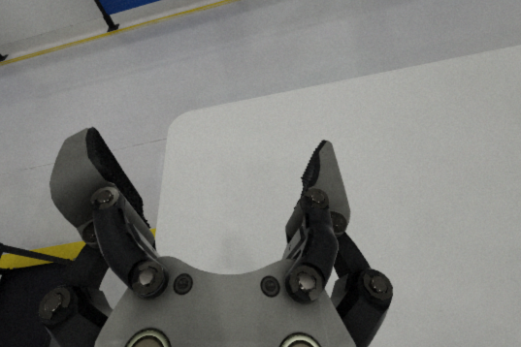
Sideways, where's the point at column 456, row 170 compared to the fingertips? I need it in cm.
right: 31
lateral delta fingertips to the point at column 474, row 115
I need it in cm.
right: 37
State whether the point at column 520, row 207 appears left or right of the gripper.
right
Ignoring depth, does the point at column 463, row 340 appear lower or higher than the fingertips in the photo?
lower
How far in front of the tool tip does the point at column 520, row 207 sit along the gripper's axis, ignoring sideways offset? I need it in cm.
4
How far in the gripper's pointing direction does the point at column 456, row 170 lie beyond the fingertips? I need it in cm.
9
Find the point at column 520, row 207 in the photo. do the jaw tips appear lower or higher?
higher
